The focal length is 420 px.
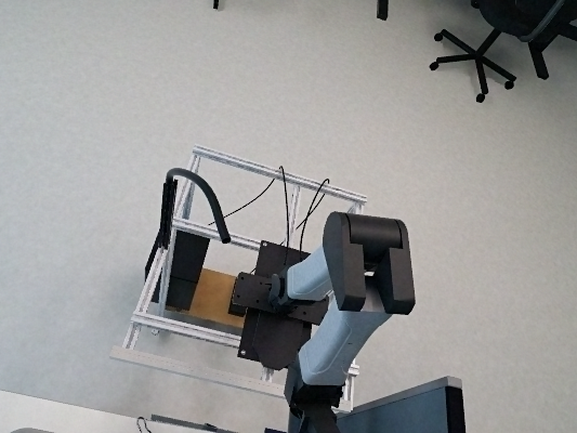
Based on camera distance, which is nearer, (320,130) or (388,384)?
(388,384)

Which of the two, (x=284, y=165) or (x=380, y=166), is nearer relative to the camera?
(x=284, y=165)

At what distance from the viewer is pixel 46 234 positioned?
5.070 feet

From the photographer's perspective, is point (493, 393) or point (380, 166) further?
point (380, 166)

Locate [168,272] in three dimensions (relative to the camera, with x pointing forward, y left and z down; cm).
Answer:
(114.5, 32.7, 15.1)

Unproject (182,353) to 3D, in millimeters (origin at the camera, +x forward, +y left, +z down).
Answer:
(1474, 371, 478)

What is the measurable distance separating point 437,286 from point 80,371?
58.43 inches

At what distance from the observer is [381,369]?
1.660 meters

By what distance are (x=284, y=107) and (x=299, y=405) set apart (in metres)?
1.834

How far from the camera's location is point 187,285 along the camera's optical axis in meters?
1.278

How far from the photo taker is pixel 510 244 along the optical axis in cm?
221.9

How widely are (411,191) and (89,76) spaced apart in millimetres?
1682

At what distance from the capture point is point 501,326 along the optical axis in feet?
6.347

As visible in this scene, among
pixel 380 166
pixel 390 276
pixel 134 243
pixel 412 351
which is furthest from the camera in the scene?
pixel 380 166

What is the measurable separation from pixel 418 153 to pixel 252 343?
1.845 meters

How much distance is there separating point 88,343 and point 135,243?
403 mm

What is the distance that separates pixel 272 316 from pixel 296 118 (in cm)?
156.2

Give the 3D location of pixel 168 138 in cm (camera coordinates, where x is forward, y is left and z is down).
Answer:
(193.3, 55.2, -36.0)

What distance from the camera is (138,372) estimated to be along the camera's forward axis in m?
1.401

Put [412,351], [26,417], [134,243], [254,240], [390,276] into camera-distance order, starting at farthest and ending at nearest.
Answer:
[412,351], [134,243], [254,240], [26,417], [390,276]

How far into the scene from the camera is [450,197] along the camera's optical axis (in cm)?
227.0

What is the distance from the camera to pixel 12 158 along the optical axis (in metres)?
1.659

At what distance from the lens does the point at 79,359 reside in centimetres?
137.0
